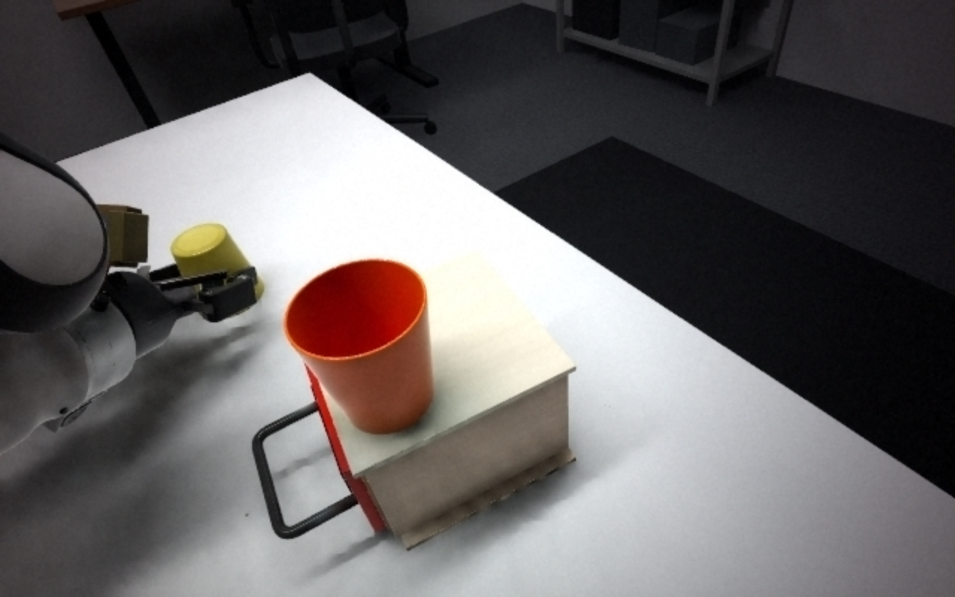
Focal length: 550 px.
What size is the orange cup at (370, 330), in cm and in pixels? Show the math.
True size ≈ 10.1 cm
Opposite edges: (325, 270), (428, 407)
Size in pixels = √((428 - 325)² + (407 - 270)²) = 171 px
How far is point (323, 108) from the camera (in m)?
0.99
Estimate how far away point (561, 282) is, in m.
0.58
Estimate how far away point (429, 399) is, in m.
0.34
